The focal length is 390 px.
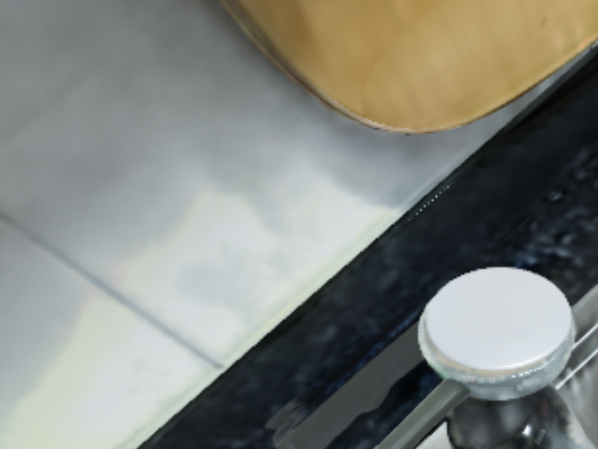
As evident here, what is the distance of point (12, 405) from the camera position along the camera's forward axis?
21.1 cm

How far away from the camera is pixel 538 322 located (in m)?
0.094

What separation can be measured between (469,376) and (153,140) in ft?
0.510

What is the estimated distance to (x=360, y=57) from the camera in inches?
6.01

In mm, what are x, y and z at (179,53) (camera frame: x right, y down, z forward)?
(-47, -73, 170)

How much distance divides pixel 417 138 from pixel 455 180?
35 mm

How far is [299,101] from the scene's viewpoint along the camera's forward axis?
0.188m

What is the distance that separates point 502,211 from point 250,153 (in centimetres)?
16.1

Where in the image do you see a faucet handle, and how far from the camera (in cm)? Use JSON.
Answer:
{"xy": [475, 318], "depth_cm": 10.3}

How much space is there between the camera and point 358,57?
152 millimetres

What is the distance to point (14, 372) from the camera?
0.672 ft

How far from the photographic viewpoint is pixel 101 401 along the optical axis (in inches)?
8.76

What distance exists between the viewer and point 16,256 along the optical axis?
0.186 metres

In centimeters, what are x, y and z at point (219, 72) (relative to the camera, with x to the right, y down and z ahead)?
(-3.1, -6.8, 17.6)
